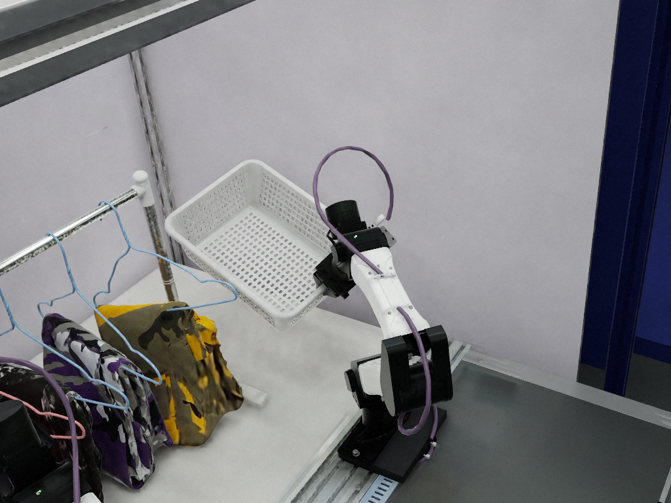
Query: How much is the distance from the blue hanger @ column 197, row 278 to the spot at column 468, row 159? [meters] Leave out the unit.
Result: 0.54
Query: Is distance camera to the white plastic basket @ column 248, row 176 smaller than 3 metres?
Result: Yes.
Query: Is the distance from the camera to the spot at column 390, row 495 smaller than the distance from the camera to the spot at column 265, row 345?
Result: Yes.
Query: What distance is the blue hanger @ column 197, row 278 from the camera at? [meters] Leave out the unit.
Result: 1.28
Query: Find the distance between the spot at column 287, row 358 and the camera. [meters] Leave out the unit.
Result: 1.67
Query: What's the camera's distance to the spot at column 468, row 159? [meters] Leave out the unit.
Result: 1.45
